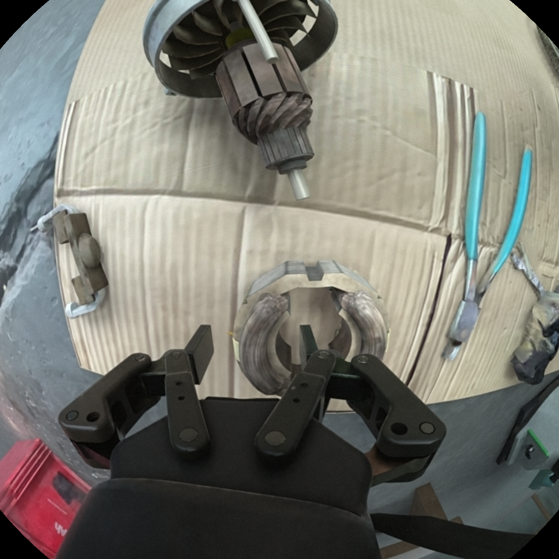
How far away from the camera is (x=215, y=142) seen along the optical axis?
156 millimetres

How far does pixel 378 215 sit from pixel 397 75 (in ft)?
0.41

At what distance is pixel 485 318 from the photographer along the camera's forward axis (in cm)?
19.7

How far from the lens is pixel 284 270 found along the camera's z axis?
144 mm

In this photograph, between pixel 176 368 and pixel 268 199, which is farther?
pixel 268 199

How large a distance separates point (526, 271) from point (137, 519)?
1.110 ft

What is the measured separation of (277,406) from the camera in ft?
0.24

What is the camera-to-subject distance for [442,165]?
0.16 meters

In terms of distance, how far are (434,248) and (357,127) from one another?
114 millimetres

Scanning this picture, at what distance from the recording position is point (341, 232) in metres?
0.17

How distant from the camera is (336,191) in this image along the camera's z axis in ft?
0.55

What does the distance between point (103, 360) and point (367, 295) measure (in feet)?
0.82

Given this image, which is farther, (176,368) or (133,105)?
(133,105)

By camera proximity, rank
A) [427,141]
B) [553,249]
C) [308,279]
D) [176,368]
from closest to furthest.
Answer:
[176,368], [308,279], [427,141], [553,249]

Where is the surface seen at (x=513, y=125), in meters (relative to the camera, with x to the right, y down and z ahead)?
(0.249, -0.163, 0.144)

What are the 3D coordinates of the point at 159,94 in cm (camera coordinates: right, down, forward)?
(-9.4, -14.6, 14.3)

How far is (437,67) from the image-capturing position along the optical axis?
0.13 meters
